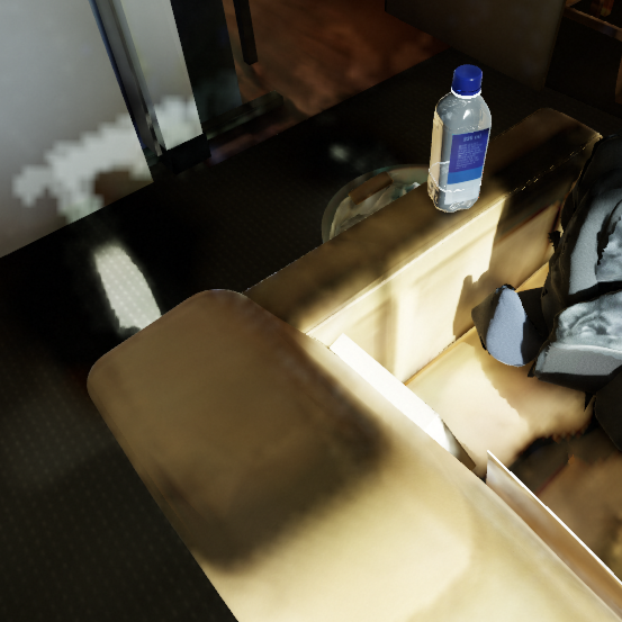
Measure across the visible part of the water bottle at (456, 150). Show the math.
Actual size ≈ 6.7 cm
Edges: (430, 147), (485, 155)
Apparent size = √((485 − 430)² + (155 − 147)²) = 56 px
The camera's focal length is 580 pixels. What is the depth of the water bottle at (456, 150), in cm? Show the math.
Distance = focal length × actual size / apparent size = 580 × 6.7 / 56 = 69.4 cm
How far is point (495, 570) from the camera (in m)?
0.343
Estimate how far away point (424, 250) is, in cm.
72.4
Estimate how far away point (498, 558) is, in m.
0.351
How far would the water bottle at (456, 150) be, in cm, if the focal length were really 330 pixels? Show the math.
Distance = focal length × actual size / apparent size = 330 × 6.7 / 56 = 39.5 cm
